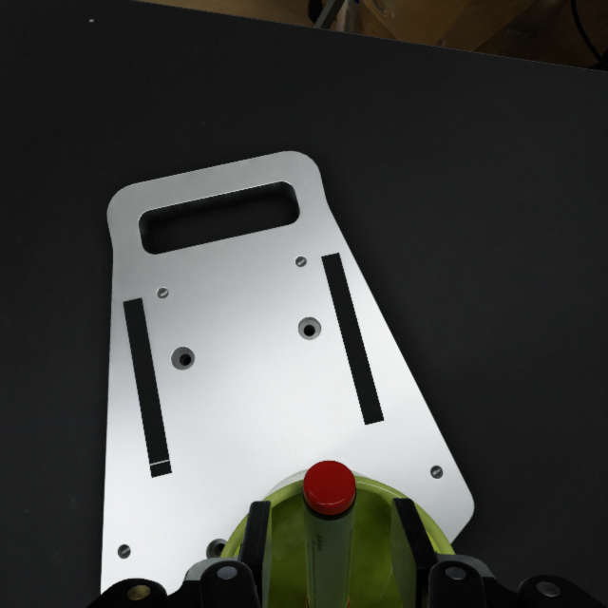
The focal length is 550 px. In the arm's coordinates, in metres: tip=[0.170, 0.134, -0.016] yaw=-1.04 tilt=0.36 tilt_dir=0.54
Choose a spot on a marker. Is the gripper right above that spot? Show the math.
Marker: at (331, 586)
Spot straight below the gripper: (327, 514)
Offset right in the picture ≈ 0.001 m
Offset up in the picture ≈ -0.025 m
Picture right, in the arm's axes = (cos(yaw), sin(yaw)) = (cos(-1.04), sin(-1.04)) = (0.506, -0.862)
Picture up, in the arm's axes = (-sin(yaw), cos(yaw)) = (0.862, 0.506)
Move = offset right · picture right + offset up · picture up = 0.001 · (0.506, -0.862) + (-0.025) · (0.862, 0.506) = (-0.021, -0.014) m
Goal = tip + move = (0.170, 0.134) + (-0.021, -0.014) = (0.149, 0.120) m
Length of the move = √((-0.021)² + (-0.014)²) = 0.025 m
Lined up (within 0.02 m)? 0.025 ≥ 0.02, so no
